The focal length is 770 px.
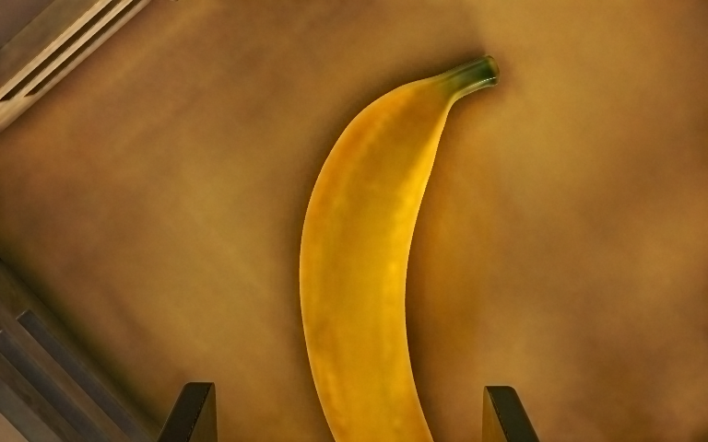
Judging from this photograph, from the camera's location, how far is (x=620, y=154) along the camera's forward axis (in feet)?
0.908

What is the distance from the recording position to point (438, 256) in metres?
0.285

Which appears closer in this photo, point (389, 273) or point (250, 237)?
point (389, 273)

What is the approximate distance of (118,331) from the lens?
292 millimetres

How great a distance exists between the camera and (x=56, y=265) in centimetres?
28.6

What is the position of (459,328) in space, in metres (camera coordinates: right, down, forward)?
(0.040, 0.041, 0.292)

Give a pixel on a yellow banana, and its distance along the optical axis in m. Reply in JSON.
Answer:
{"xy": [374, 369], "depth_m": 0.256}

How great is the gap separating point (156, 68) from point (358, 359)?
4.86 inches

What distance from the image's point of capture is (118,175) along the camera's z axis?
278mm

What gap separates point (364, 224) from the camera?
9.61 inches

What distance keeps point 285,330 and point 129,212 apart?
0.239ft

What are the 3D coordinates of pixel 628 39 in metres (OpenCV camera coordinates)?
(0.096, -0.064, 0.268)

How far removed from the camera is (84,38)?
0.242 metres

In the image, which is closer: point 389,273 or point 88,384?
point 389,273

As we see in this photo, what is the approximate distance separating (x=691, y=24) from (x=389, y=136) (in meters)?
0.116

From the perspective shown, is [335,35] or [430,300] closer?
[335,35]

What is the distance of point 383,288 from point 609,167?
0.097 metres

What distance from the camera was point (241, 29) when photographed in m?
0.267
